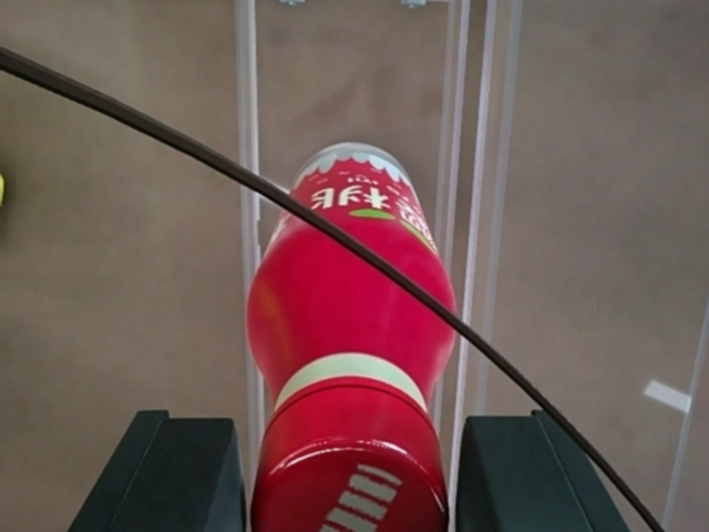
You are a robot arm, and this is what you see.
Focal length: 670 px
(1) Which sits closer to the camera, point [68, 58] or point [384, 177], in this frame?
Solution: point [384, 177]
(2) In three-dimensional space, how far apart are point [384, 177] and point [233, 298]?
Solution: around 0.110 m
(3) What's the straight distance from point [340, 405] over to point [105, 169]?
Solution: around 0.207 m
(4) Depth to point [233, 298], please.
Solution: around 0.284 m
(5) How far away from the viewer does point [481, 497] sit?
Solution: around 0.082 m
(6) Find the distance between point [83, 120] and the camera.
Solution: around 0.260 m
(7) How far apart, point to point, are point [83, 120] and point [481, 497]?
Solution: around 0.231 m
